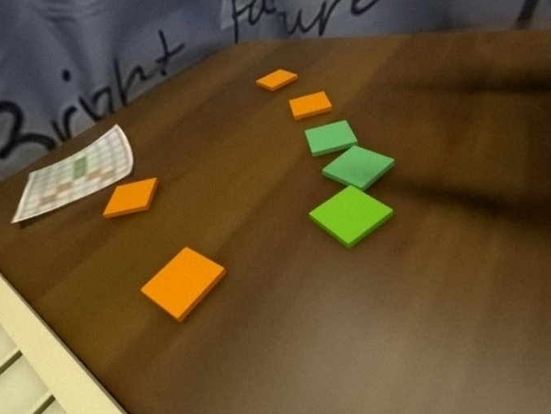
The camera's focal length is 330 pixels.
Depth to the pattern card at <79, 173>, please. ~23.7 centimeters
Depth to the green square tile at <332, 141>, please. ~18.7 centimeters
Depth to the orange square tile at <313, 105>, please. ~22.5 centimeters
Depth to pixel <528, 210>, please. ~12.6 centimeters
Depth to pixel <46, 254>, please. ~17.8 centimeters
